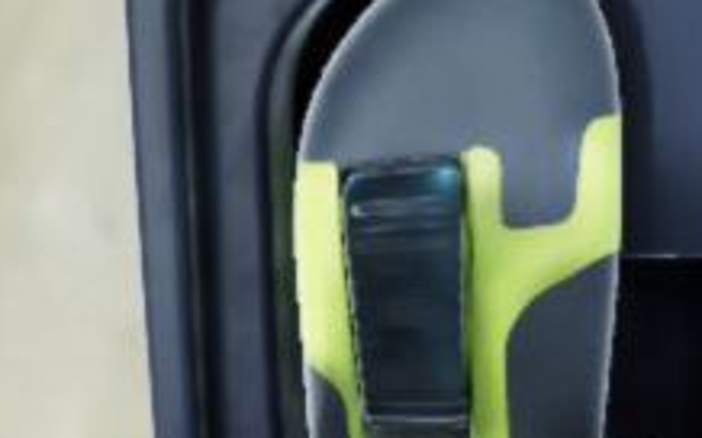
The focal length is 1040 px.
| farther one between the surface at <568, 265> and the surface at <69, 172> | The surface at <69, 172> |
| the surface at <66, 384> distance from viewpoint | 18.1cm |
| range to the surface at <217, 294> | 13.8cm |
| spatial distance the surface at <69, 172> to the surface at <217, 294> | 4.3cm |
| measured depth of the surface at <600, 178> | 11.1cm |
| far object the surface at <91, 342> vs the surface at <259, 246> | The surface at <91, 342> |
